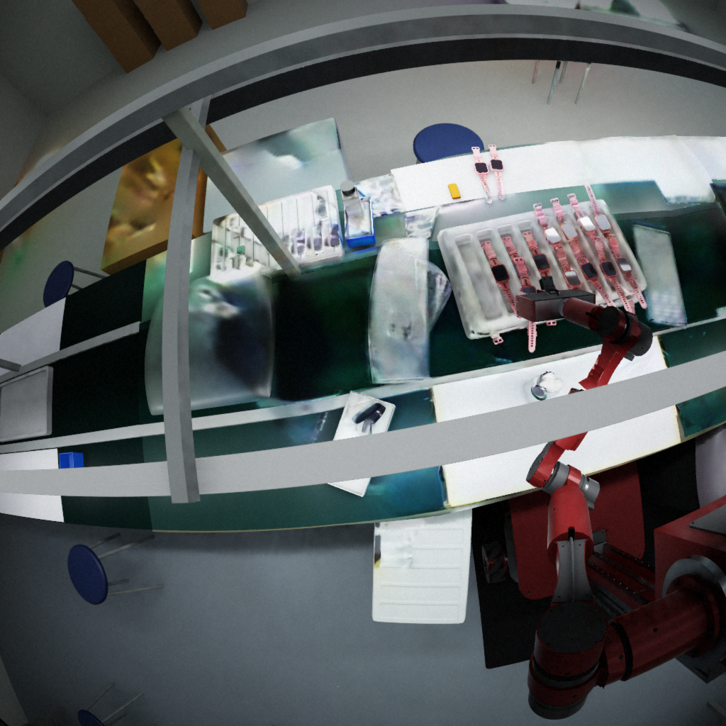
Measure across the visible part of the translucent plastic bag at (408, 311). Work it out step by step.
Real span ≈ 18.8 cm
Opposite edges: (368, 308), (440, 314)
Span in the image = sqrt((440 - 368)^2 + (314 - 308)^2) = 72 px
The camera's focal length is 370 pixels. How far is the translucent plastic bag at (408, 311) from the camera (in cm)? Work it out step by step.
Distance from the camera = focal length * real span / span in the image = 370 * 18.8 / 72 = 96.6 cm
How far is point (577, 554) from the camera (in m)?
0.409
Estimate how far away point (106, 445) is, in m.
1.033
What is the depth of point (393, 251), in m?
0.992
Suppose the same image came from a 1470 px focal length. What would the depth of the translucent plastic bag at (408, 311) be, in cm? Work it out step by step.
Distance from the camera = focal length * real span / span in the image = 1470 * 18.8 / 72 = 383.8 cm
